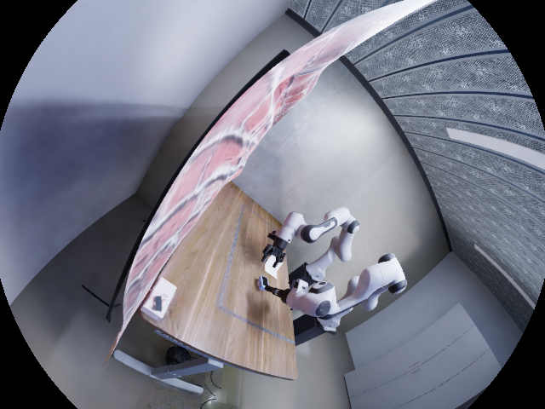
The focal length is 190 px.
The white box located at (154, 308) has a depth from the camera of 453 mm.
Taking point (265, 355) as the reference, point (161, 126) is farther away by 678 mm.
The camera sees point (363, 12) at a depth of 655 mm.
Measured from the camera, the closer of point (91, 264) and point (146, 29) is point (146, 29).
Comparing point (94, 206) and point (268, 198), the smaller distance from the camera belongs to point (94, 206).
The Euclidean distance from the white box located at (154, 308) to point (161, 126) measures 1403 mm.
